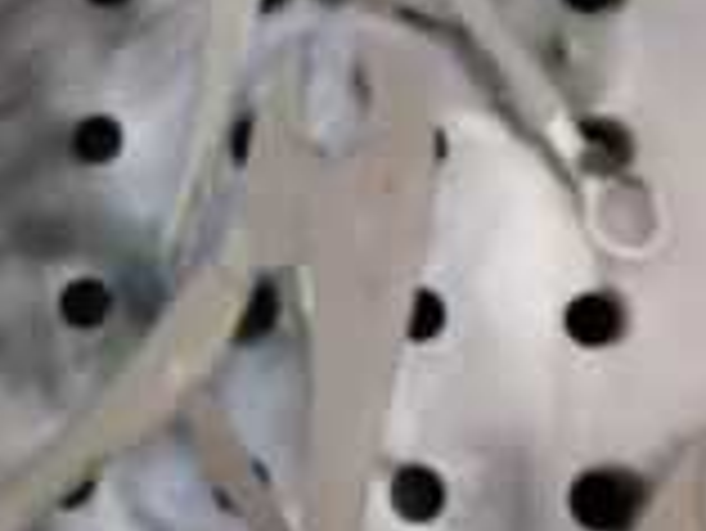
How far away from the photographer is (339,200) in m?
0.22

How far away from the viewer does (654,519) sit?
0.693 ft

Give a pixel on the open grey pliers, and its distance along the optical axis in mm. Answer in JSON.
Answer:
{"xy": [344, 222], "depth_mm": 216}

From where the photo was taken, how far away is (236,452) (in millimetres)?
207

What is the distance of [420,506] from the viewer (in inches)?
11.42
